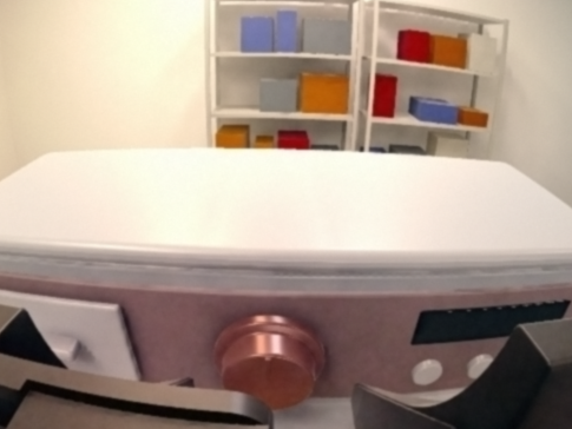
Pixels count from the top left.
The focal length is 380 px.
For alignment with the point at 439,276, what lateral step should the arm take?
right: 69 mm
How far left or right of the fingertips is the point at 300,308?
right: 10 mm
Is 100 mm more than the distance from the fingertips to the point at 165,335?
yes
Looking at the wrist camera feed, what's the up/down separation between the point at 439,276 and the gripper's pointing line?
up: 45 mm
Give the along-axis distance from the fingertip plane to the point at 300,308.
around 17 mm
